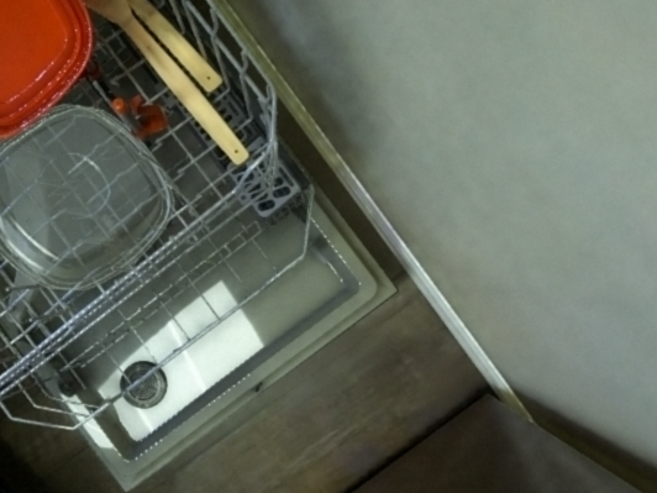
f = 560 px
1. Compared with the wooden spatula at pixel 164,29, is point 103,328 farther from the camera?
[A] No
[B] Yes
[B]
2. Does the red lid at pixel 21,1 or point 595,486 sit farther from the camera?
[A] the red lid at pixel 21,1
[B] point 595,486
[B]
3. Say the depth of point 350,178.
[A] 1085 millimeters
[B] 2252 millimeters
[A]
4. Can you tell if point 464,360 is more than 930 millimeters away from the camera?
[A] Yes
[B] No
[A]
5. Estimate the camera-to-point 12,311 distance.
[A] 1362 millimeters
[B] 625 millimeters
[B]
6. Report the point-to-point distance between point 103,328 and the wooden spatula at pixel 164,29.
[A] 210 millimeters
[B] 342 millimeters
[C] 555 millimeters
[C]
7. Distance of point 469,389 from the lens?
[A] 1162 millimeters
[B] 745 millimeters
[A]
